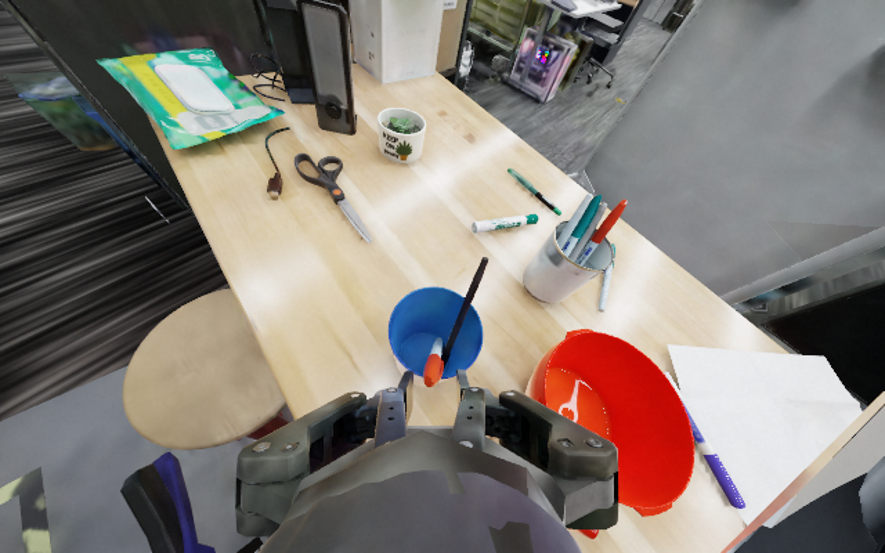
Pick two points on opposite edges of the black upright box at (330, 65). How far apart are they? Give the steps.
Real span: about 7.0 cm
Endpoints: (308, 70), (352, 62)
Span in the image = sqrt((352 - 308)^2 + (70 - 62)^2) = 45 px
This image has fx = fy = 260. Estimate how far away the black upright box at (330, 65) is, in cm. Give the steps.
Distance = focal length * real span / span in the image = 260 * 7.0 / 45 = 40.4 cm
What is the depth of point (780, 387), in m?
0.368
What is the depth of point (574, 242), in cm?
32.8
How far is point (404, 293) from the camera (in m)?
0.342
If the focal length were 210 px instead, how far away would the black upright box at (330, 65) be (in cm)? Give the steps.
Distance = focal length * real span / span in the image = 210 * 7.0 / 45 = 32.7 cm
